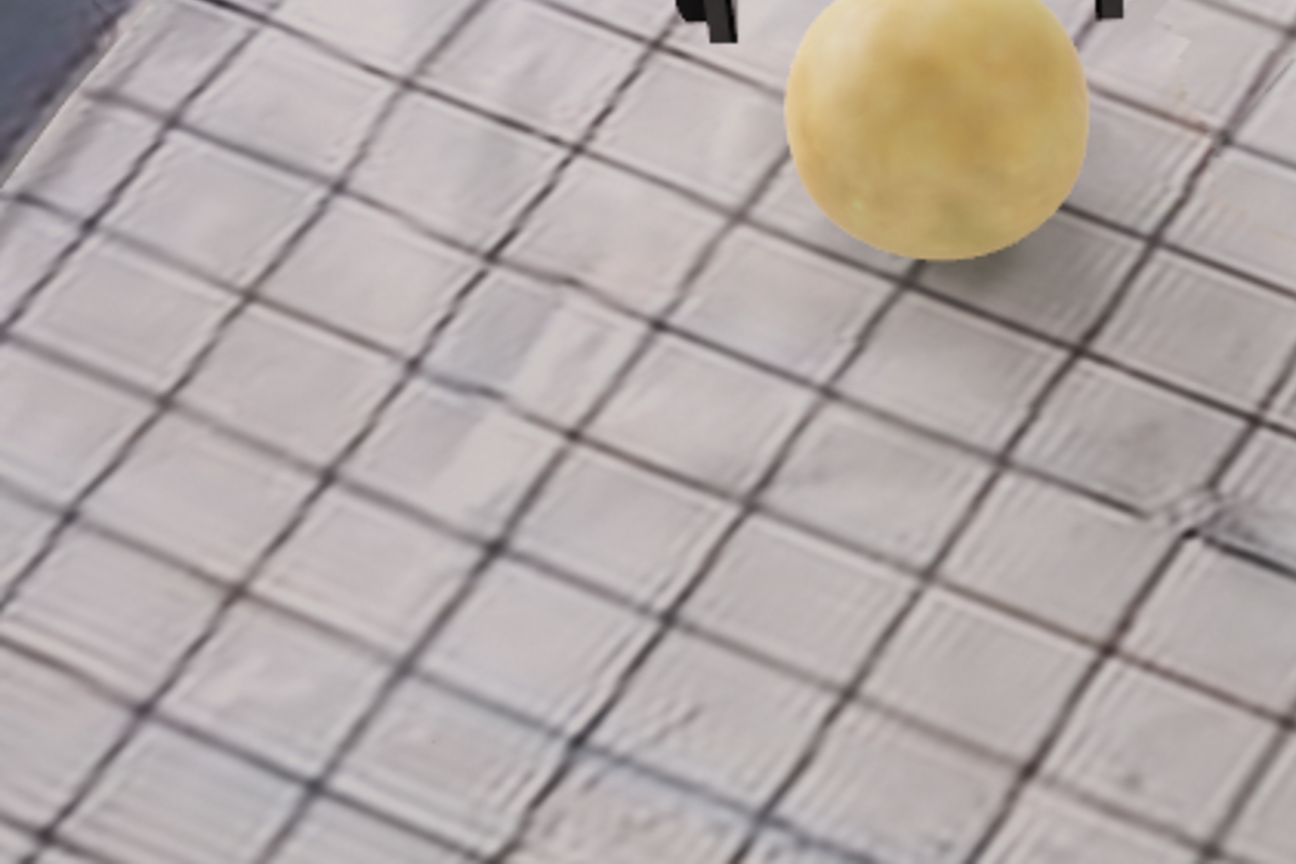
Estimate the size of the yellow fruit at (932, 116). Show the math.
Actual size: about 7.4 cm
Endpoints: (830, 220), (1045, 4)
Size in pixels = sqrt((1045 - 830)^2 + (220 - 4)^2) = 305 px
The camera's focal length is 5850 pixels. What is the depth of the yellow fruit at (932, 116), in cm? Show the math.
Distance from the camera = focal length * actual size / size in pixels = 5850 * 7.4 / 305 = 141.9 cm
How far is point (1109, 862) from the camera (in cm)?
133.0
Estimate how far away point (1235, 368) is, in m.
1.420
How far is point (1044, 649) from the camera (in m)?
1.369
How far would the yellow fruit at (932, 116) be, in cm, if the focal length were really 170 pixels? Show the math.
Distance from the camera = focal length * actual size / size in pixels = 170 * 7.4 / 305 = 4.1 cm
